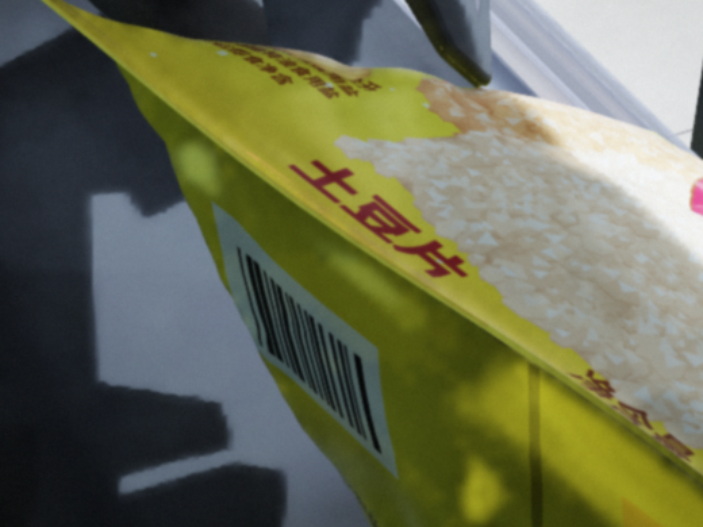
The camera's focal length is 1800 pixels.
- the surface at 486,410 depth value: 25.0 centimeters
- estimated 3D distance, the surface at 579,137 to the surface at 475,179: 3.0 centimeters
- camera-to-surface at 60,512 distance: 41.9 centimeters
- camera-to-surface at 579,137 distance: 29.0 centimeters
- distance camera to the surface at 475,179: 26.7 centimeters
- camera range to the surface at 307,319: 28.2 centimeters
